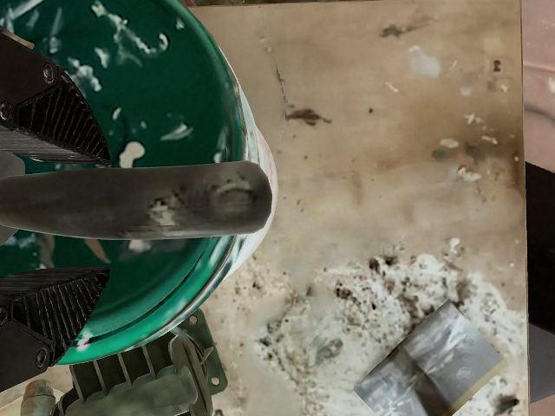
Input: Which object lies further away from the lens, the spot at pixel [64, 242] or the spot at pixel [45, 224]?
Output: the spot at pixel [64, 242]
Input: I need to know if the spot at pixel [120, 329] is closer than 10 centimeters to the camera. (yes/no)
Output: no
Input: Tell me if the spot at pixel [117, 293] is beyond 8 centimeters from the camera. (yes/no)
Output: yes
